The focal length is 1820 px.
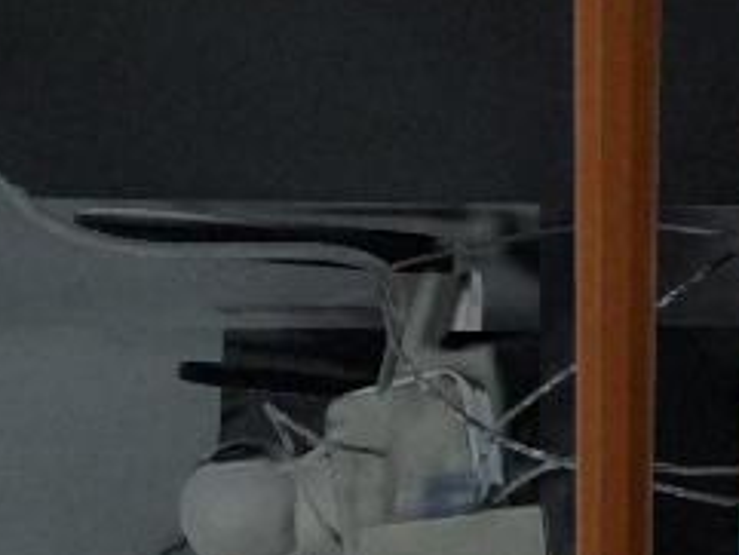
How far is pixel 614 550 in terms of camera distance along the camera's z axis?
0.093 meters

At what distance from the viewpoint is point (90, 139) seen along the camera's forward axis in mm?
695

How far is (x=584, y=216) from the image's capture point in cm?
8.8

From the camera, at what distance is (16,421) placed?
1.216 m

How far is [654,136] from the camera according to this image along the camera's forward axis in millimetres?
87

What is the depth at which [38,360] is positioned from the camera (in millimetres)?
1225

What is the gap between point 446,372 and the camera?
32.30 inches
